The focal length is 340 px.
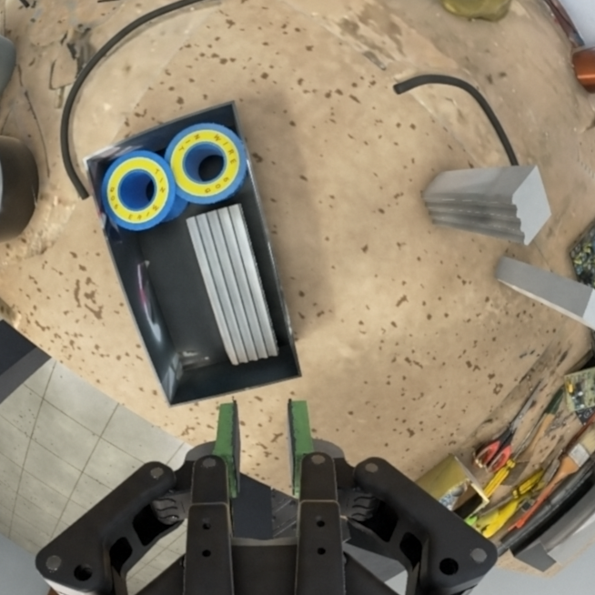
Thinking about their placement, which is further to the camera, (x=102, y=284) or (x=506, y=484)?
(x=506, y=484)

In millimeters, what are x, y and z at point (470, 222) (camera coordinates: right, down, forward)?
(115, -52, 202)

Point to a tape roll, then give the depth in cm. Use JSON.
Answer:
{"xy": [20, 166], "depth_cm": 18.4}

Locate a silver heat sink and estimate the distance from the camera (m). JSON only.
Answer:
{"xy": [505, 212], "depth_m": 0.157}

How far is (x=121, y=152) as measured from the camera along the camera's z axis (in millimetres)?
186

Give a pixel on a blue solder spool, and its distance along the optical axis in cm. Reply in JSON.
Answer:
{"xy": [119, 179], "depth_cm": 18.0}

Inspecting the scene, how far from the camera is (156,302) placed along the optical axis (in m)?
0.243

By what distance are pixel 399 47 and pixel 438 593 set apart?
0.324m

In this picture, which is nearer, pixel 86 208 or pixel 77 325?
pixel 86 208

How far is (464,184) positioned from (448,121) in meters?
0.082

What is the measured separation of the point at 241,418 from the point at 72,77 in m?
0.337

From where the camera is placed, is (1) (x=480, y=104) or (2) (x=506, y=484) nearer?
(1) (x=480, y=104)

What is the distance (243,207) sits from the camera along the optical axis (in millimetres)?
238

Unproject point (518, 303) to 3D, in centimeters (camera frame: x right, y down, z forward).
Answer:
(22.0, 0.0, 28.8)

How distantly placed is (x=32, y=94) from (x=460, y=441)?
21.62 inches

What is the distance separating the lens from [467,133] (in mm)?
240

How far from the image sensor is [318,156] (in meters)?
0.236

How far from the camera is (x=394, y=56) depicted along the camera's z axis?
8.58 inches

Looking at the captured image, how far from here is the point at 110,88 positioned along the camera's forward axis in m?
0.201

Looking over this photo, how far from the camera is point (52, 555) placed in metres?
0.055
